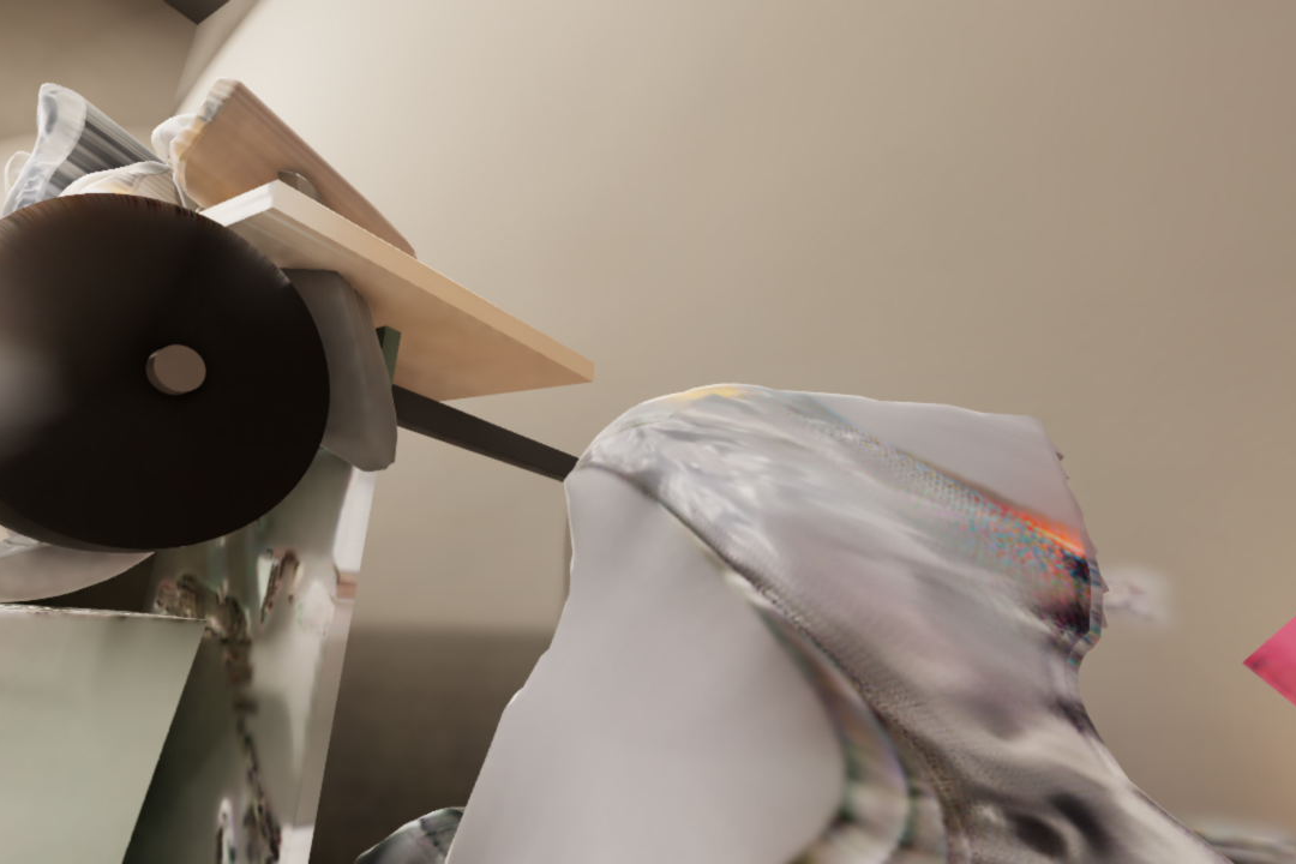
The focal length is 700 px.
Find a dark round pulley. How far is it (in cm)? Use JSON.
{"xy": [39, 322], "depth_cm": 33.6}
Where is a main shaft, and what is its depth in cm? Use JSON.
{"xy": [187, 375], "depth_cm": 38.4}
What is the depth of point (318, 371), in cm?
46.2
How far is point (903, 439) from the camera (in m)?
0.373
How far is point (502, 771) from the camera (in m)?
0.344
